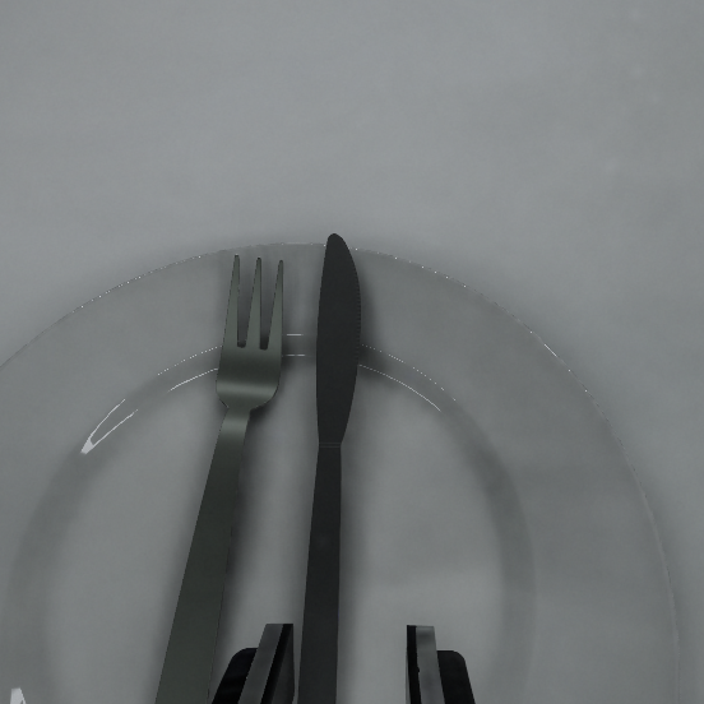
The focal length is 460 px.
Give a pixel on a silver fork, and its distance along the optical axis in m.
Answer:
(244, 369), 0.195 m

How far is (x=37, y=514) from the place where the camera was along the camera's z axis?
0.562ft

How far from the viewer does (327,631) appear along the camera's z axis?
14.7cm

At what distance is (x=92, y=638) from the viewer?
15.8 centimetres

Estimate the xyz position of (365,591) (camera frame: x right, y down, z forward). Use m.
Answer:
(0.005, 0.083, 0.158)

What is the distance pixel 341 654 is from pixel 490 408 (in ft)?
0.327

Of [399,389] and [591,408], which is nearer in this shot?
[591,408]

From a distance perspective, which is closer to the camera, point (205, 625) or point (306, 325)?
point (205, 625)

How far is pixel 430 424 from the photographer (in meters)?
0.186

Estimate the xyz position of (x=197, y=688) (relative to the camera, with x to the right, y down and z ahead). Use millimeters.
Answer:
(-48, 104, 145)

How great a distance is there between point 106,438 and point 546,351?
17.5cm

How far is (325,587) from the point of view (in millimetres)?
152

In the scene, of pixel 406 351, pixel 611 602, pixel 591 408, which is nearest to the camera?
pixel 611 602

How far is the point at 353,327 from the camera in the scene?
186mm

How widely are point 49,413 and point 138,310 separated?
0.165 ft

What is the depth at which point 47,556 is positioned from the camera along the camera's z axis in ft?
0.557

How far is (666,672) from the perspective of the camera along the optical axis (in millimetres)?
128

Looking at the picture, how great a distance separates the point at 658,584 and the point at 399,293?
0.447 ft
